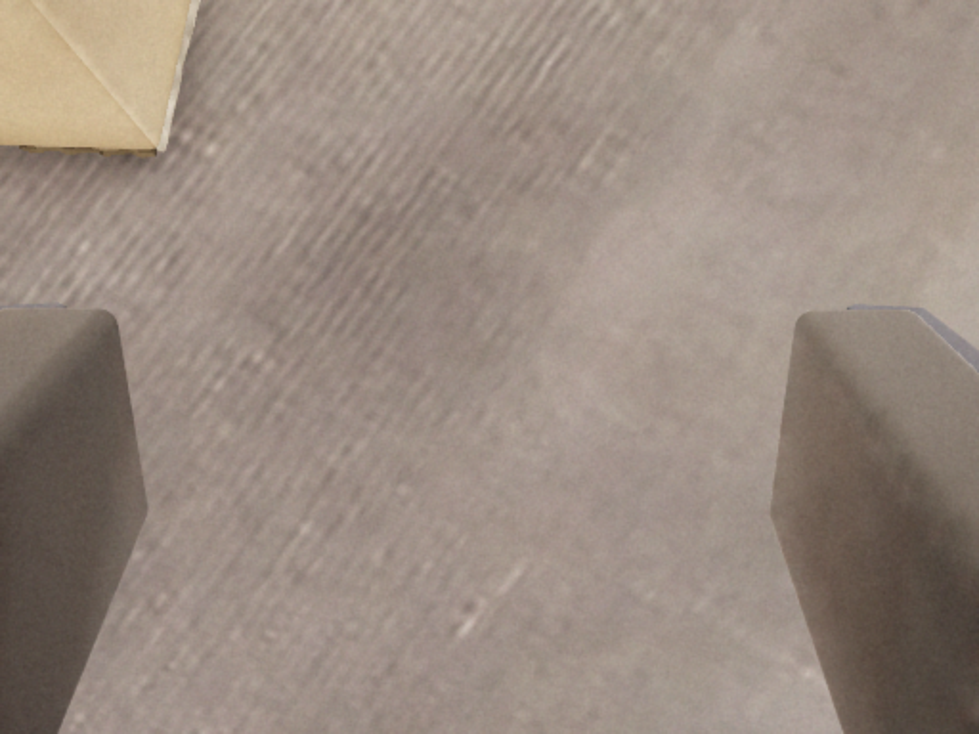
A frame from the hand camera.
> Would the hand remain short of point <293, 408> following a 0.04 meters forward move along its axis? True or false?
true
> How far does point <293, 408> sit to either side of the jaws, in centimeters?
2.9 centimeters to the left
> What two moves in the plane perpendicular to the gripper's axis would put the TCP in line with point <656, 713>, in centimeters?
2.8 centimeters to the right, 7.8 centimeters down
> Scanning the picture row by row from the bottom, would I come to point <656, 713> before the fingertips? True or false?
true
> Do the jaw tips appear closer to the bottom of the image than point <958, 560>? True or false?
false
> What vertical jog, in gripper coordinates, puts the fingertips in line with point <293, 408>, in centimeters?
4.0 centimeters down
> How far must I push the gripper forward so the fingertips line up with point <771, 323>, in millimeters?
roughly 83 millimeters
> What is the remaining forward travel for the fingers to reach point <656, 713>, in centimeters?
roughly 4.4 centimeters
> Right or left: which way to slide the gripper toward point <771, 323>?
right
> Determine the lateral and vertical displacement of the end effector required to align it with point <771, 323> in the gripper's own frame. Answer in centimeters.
4.9 centimeters to the right, 3.0 centimeters down
